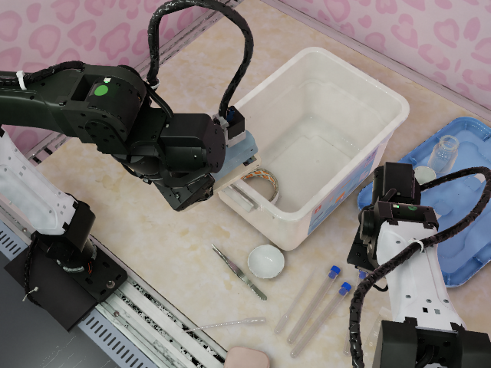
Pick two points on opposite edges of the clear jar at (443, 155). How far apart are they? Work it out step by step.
Actual size ≈ 4.3 cm
Edge pixels: (432, 150), (454, 160)
Size in the image = √((454 - 432)² + (160 - 150)²) = 24 px
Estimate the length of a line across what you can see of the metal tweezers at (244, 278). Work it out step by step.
Actual size ≈ 11.9 cm
Edge pixels: (218, 252), (266, 300)
Size in the image = √((266 - 218)² + (300 - 252)²) = 68 px
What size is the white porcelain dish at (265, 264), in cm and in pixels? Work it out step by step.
Actual size ≈ 6.4 cm
Edge pixels: (247, 261), (284, 261)
Size in the image = 284 - 247 = 37 px
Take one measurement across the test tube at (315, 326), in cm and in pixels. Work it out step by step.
Actual size ≈ 15.1 cm
Edge pixels: (291, 357), (345, 288)
Size in the image = √((345 - 291)² + (357 - 288)²) = 88 px
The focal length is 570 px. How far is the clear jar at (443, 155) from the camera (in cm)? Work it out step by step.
Depth = focal length · actual size / size in the image = 570 · 4.3 / 24 = 102.1 cm
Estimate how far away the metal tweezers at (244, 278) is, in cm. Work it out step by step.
Depth = focal length · actual size / size in the image = 570 · 11.9 / 68 = 99.8 cm
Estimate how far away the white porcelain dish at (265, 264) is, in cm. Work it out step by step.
Depth = focal length · actual size / size in the image = 570 · 6.4 / 37 = 98.6 cm
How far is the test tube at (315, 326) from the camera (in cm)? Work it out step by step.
Depth = focal length · actual size / size in the image = 570 · 15.1 / 88 = 97.8 cm
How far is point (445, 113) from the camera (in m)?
1.183
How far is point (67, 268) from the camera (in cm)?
99.3
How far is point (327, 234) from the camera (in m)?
1.040
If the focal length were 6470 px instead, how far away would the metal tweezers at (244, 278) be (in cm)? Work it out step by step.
Depth = focal length · actual size / size in the image = 6470 · 11.9 / 68 = 1132.2 cm
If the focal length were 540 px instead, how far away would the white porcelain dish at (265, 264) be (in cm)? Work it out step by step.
Depth = focal length · actual size / size in the image = 540 · 6.4 / 37 = 93.4 cm
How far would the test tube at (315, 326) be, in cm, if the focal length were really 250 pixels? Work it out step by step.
Depth = focal length · actual size / size in the image = 250 · 15.1 / 88 = 42.9 cm
